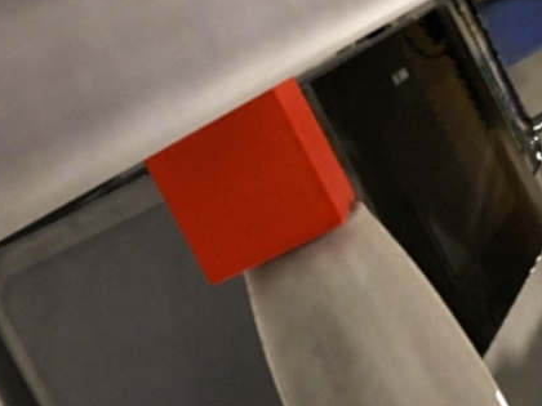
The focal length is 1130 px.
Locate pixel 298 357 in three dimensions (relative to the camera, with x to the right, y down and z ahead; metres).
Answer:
(0.009, 0.050, 0.364)

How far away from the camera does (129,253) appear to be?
0.763 m

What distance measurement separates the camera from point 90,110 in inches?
5.29

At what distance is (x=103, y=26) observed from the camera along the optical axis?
0.468 ft

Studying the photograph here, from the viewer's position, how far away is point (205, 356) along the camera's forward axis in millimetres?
764

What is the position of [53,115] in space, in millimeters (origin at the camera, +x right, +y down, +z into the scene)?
(-25, -10, 129)

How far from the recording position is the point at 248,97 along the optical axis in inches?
6.94

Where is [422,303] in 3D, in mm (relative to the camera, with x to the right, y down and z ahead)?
(49, 33, 369)

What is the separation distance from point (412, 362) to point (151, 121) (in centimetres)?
23.0

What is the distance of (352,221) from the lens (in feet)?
1.208

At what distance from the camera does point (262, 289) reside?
370 millimetres

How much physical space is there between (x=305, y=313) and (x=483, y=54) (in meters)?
1.372

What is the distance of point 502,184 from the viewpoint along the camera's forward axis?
1007 millimetres

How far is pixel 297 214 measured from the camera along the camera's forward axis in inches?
14.02
